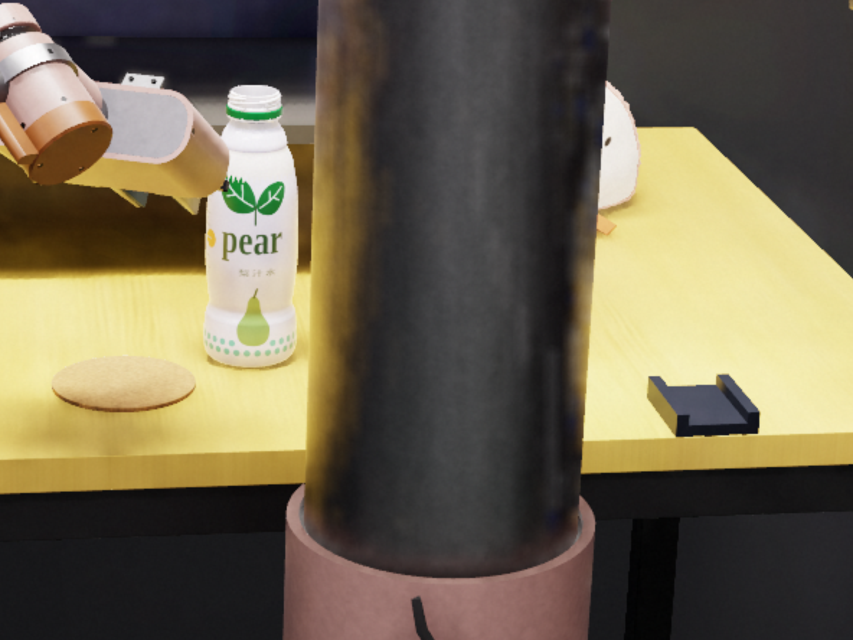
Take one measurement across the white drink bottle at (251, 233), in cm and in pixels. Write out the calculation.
True size ≈ 20.4 cm
Edges: (249, 367), (254, 85)
Apparent size = √((254 − 249)² + (367 − 85)²) = 282 px
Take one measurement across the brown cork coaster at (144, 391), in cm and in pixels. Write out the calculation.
True size ≈ 10.0 cm
Edges: (52, 384), (195, 384)
Apparent size = 195 − 52 = 143 px
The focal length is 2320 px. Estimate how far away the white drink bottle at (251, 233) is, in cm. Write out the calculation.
Distance = focal length × true size ÷ apparent size = 2320 × 20.4 ÷ 282 = 167.8 cm
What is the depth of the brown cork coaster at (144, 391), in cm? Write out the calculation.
Distance = focal length × true size ÷ apparent size = 2320 × 10.0 ÷ 143 = 162.2 cm
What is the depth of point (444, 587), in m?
1.241
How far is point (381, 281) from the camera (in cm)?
121.3
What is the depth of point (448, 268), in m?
1.201
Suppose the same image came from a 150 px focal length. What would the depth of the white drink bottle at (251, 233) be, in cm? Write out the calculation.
Distance = focal length × true size ÷ apparent size = 150 × 20.4 ÷ 282 = 10.9 cm
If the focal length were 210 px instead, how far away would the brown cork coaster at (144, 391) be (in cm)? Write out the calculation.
Distance = focal length × true size ÷ apparent size = 210 × 10.0 ÷ 143 = 14.7 cm
